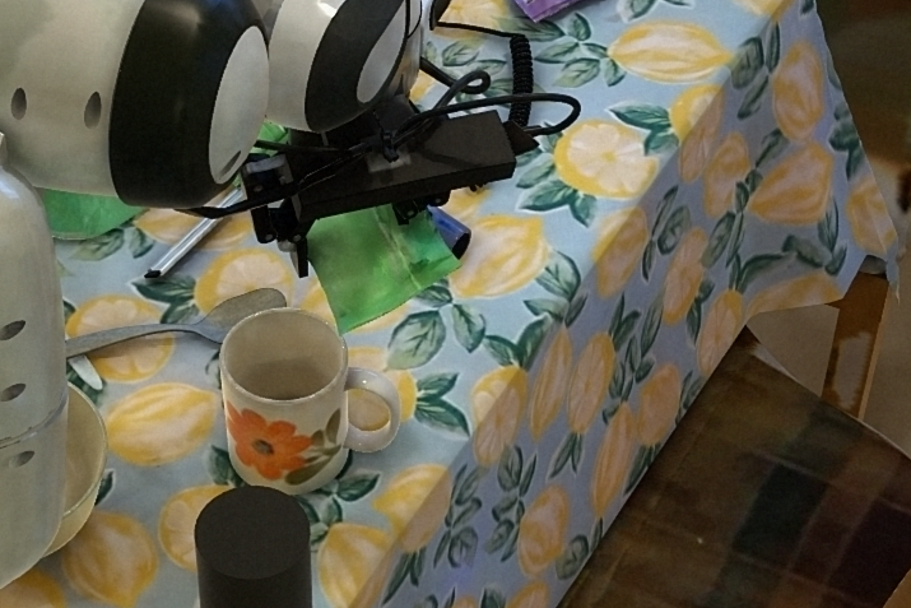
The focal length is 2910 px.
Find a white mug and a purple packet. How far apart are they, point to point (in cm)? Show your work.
White mug: at (273, 351), depth ≈ 195.8 cm
Purple packet: at (545, 0), depth ≈ 223.5 cm
Difference in the image plane ≈ 33.8 cm
Depth difference = 223.5 - 195.8 = 27.7 cm
Total distance = sqrt(difference in the image plane^2 + depth difference^2) = sqrt(33.8^2 + 27.7^2) = 43.7 cm
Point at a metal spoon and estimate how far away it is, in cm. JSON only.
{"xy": [218, 315], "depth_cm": 204.7}
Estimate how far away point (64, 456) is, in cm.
128.5
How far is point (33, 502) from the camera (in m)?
1.267
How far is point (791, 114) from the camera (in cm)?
232.5
